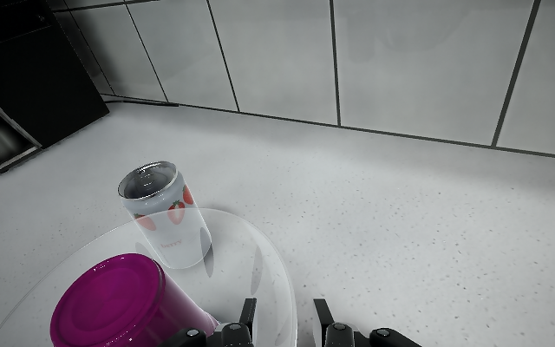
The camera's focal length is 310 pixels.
<question>Which one is farther, camera-wise: pixel (72, 171) or pixel (303, 315)?
[A] pixel (303, 315)
[B] pixel (72, 171)</question>
<answer>[B]</answer>
<question>Need depth of pixel (453, 245) from the camera.
[A] 195 cm
[B] 55 cm
[C] 104 cm
[D] 29 cm</question>
<answer>[D]</answer>
<question>If you measured straight from the soda can @ (156, 182) to pixel (303, 315) with a ruler, what would you get?
[A] 17 cm
[B] 37 cm
[C] 25 cm
[D] 12 cm</question>
<answer>[A]</answer>
<question>How far is it from pixel (444, 203) over to pixel (404, 252)?
[A] 12 cm
[B] 8 cm
[C] 18 cm</question>
<answer>[B]</answer>
<question>I need to know if the soda can @ (156, 182) is closer than 60 cm to the camera.
[A] Yes
[B] No</question>
<answer>[A]</answer>
<question>I want to know how far pixel (453, 245) is from pixel (445, 179).
[A] 16 cm
[B] 46 cm
[C] 27 cm
[D] 10 cm</question>
<answer>[D]</answer>
<question>Depth of pixel (404, 252) from the viewer?
[A] 3 cm
[B] 6 cm
[C] 14 cm
[D] 29 cm</question>
<answer>[D]</answer>
<question>What's the camera's distance to pixel (521, 150)?
[A] 21 cm
[B] 37 cm</question>
<answer>[B]</answer>
